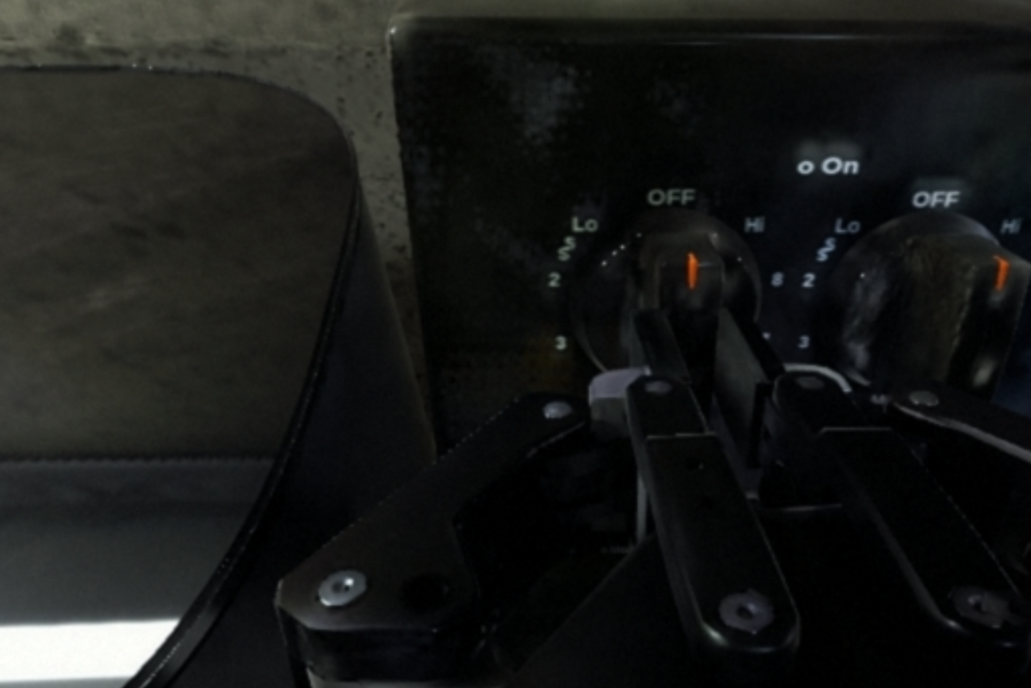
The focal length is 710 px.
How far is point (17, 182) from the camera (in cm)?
19.6
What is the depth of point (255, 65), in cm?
26.9
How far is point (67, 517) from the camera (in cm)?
12.5
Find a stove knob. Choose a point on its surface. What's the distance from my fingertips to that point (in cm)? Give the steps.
Where the fingertips would meet: pixel (687, 346), depth ≈ 17.1 cm
Stove knob: pixel (961, 321), depth ≈ 16.9 cm
Ahead = object depth − fingertip depth = 16.9 − 17.1 = -0.2 cm
Right of the fingertips ≈ 6.5 cm
Down from the fingertips ≈ -0.6 cm
Total distance = √(ahead² + right² + down²) = √((-0.2)² + 6.5² + (-0.6)²) = 6.5 cm
